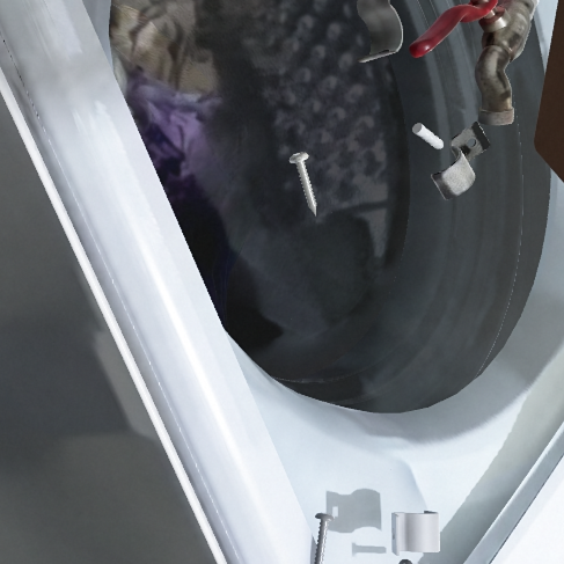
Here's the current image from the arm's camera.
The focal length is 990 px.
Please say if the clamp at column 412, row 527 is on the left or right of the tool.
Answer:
Right.
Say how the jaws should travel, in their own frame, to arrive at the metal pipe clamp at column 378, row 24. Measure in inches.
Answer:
5.3 in to the right; 5.2 in down; 15.3 in forward.
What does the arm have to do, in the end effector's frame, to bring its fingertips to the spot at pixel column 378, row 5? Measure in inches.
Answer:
5.2 in to the right; 4.7 in down; 15.2 in forward.
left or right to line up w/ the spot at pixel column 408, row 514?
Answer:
Right.
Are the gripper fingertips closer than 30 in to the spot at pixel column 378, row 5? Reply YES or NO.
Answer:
YES.
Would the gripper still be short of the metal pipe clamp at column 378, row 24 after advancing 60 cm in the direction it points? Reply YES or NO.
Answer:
NO.
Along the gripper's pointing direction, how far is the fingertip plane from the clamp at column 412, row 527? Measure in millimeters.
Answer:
Approximately 237 mm.
